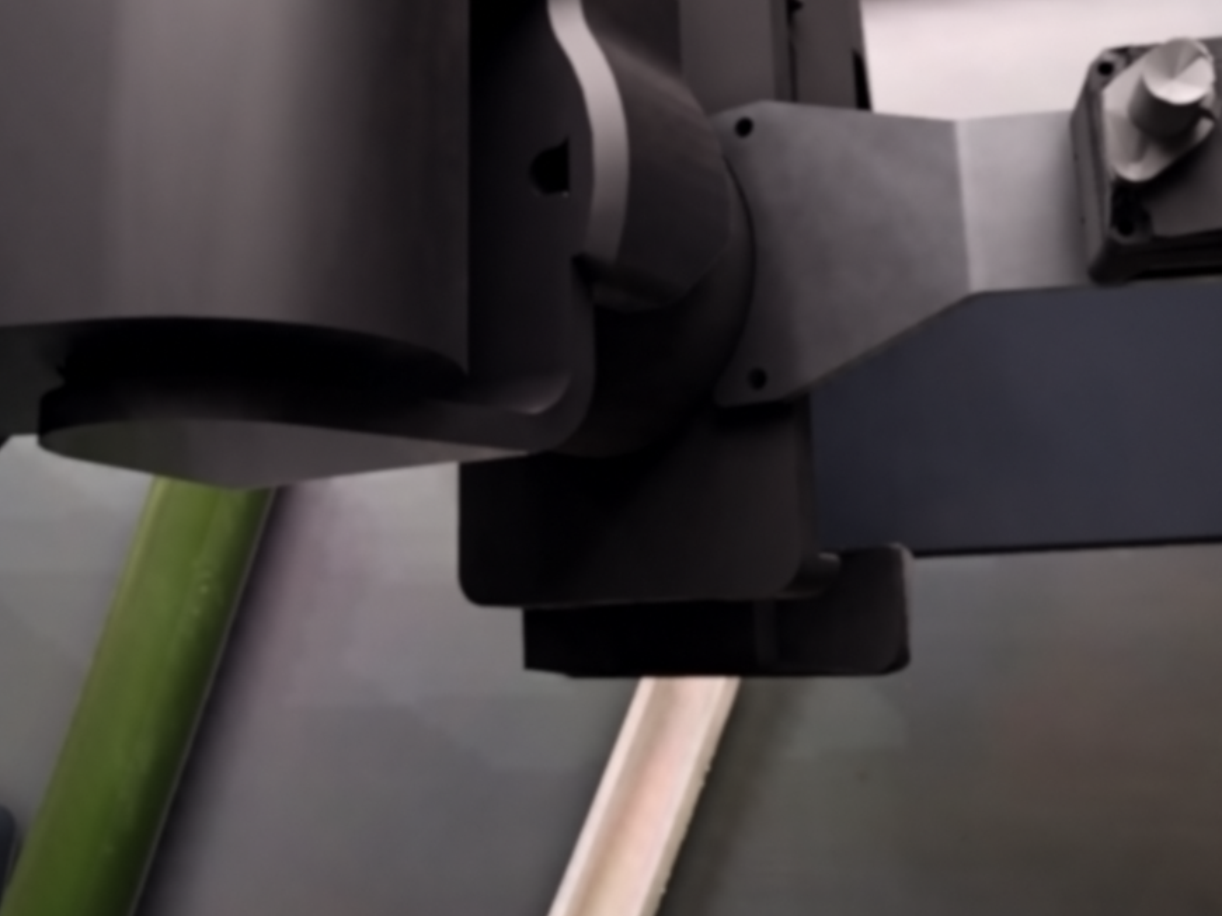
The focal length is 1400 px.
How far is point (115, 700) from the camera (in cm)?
43.4
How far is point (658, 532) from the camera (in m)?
0.22
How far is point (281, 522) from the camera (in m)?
0.48
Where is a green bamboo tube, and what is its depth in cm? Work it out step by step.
Location: (62, 883)
Edges: (32, 823), (148, 868)
Span in the image = √((148 − 32)² + (868 − 823)²) = 124 px
Real span ≈ 3.8 cm
Depth = focal length × real span / span in the image = 1400 × 3.8 / 124 = 42.9 cm
